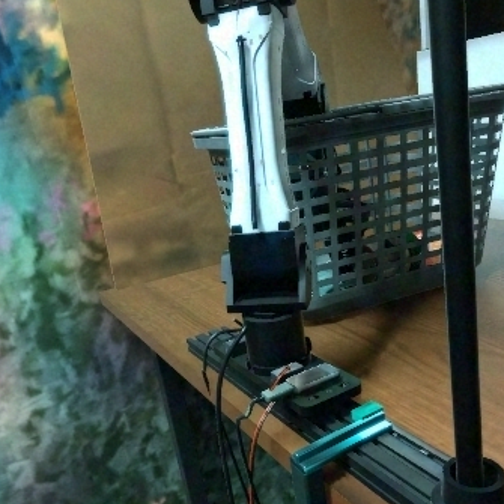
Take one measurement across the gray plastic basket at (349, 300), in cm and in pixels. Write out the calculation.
True size ≈ 28.0 cm
Opposite edges: (357, 104), (377, 304)
Size in pixels = √((377 - 357)² + (304 - 104)²) = 201 px
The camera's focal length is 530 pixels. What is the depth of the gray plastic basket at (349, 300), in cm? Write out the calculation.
Depth = focal length × true size / size in pixels = 530 × 28.0 / 201 = 73.8 cm
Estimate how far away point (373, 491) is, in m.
0.426
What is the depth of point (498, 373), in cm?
56.8
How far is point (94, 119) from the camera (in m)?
0.994
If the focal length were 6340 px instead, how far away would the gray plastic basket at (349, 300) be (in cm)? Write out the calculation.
Depth = focal length × true size / size in pixels = 6340 × 28.0 / 201 = 883.2 cm
